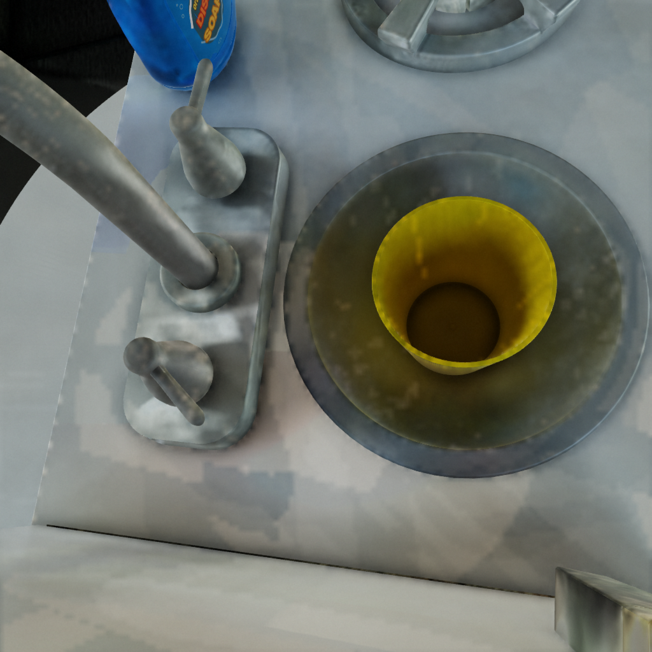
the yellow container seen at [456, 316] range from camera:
33.6 centimetres
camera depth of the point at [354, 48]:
32.2 centimetres
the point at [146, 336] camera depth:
27.9 centimetres
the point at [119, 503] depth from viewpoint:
27.7 centimetres
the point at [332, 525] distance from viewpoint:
26.1 centimetres
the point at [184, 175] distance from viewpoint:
29.8 centimetres
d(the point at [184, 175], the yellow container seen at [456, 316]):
16.3 centimetres
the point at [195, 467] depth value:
27.6 centimetres
